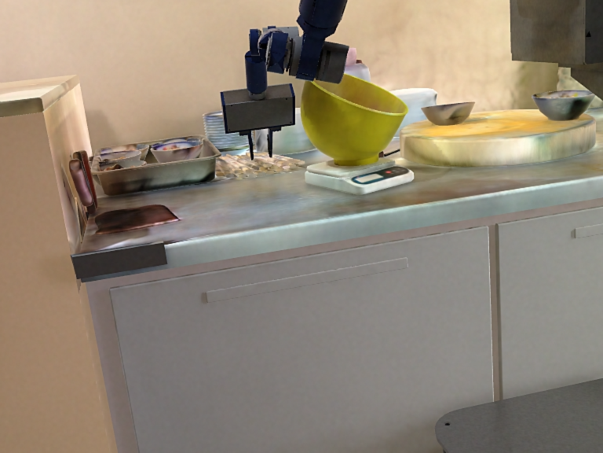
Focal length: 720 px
Prompt: In this picture, how far from the camera is point x=541, y=444 (meters)? Format: JSON
Response: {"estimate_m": 1.2}

Prompt: In this picture, how far from the camera is the dark reddish-brown slab at x=109, y=219 (meters)? Format: JSON
Response: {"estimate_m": 1.3}

Prompt: In this picture, how far from the camera is the white kitchen scale at x=359, y=174 (meters)? Format: JSON
Response: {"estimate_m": 1.4}

Prompt: In this picture, how far from the camera is the small bowl at x=546, y=101 (meters)? Format: JSON
Response: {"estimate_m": 1.5}

Prompt: In this picture, how far from the camera is point x=169, y=216 (meters)? Format: JSON
Response: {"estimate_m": 1.3}

Prompt: In this picture, how far from the camera is the yellow-green bowl at x=329, y=116 (meters)? Format: JSON
Response: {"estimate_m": 1.3}

Prompt: what depth is the round cutting board at x=524, y=144 at
I need it in meters. Format: JSON
Response: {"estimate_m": 1.4}

